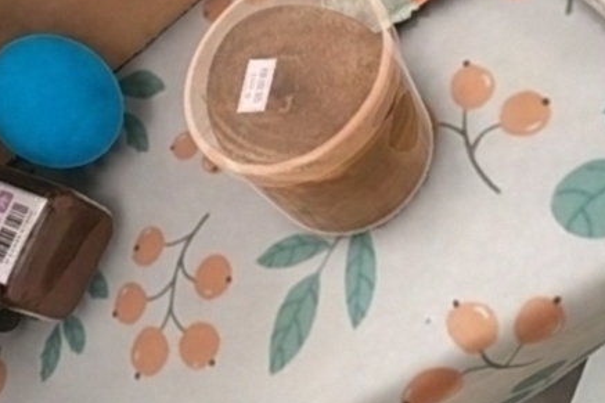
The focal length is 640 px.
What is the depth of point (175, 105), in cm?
33.0
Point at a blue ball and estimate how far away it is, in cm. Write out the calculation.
Location: (26, 96)
Opposite edges: (52, 36), (52, 167)
Apparent size = 167 - 36 = 131 px
Actual size: about 5.9 cm
Depth = focal length * actual size / apparent size = 640 * 5.9 / 131 = 28.8 cm
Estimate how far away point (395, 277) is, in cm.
26.1
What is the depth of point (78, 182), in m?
0.339
